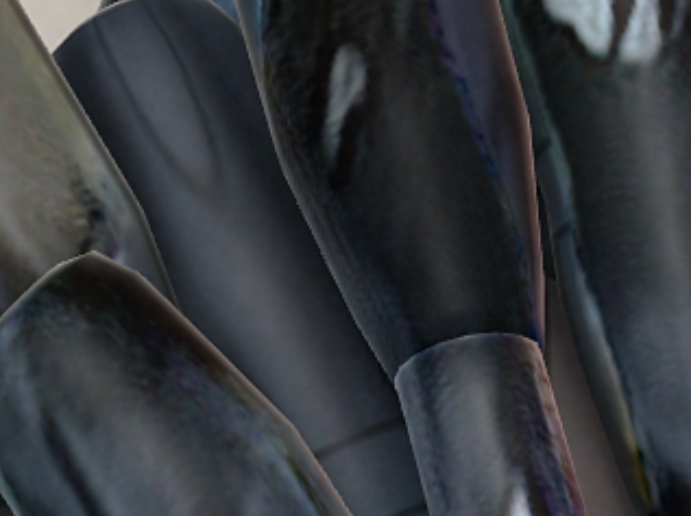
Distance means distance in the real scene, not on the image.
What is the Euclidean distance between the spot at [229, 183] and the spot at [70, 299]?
7.1 centimetres.
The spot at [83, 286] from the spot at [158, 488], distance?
4.4 centimetres.
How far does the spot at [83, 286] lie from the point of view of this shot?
64.6 centimetres.
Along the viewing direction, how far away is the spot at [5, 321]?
64.7 centimetres.
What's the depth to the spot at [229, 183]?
70.4 centimetres.
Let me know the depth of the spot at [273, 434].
64.2 centimetres.
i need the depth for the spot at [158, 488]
63.2 centimetres.
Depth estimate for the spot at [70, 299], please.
64.3 centimetres.
